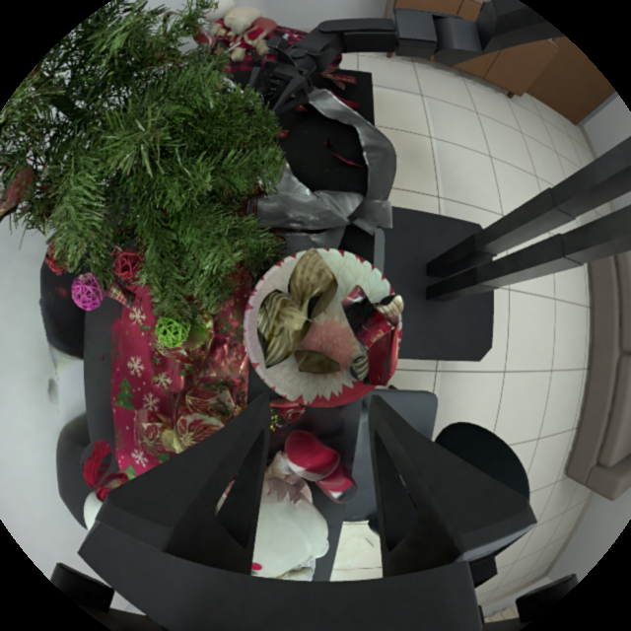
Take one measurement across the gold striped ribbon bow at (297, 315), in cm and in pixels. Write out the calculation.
True size ≈ 9.7 cm
Endpoints: (296, 264), (299, 371)
Size in pixels = √((299 − 296)² + (371 − 264)²) = 107 px
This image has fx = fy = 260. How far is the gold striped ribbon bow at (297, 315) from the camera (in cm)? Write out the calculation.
Distance from the camera = focal length × true size / size in pixels = 260 × 9.7 / 107 = 23.6 cm
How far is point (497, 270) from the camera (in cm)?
49.4
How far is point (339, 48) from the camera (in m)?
0.327
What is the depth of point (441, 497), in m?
0.038
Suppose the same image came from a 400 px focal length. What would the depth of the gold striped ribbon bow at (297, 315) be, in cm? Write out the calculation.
Distance from the camera = focal length × true size / size in pixels = 400 × 9.7 / 107 = 36.3 cm
